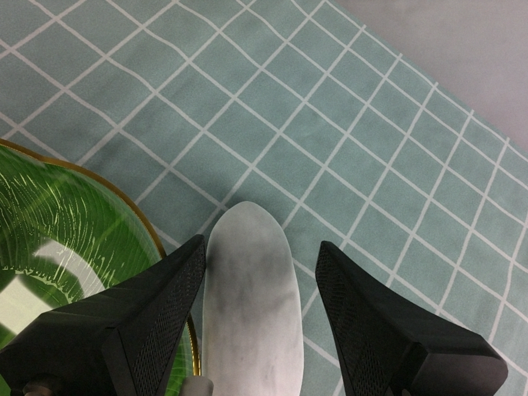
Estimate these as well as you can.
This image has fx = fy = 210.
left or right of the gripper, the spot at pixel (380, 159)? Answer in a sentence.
I'm going with right.

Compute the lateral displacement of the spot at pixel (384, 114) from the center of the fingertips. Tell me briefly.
Estimate: 11.4 cm right.

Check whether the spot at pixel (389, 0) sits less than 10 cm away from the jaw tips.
no

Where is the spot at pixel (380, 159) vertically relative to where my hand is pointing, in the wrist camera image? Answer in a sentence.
You need 3.3 cm up.

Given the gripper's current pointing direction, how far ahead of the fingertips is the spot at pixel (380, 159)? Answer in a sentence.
The spot at pixel (380, 159) is 9.1 cm ahead.

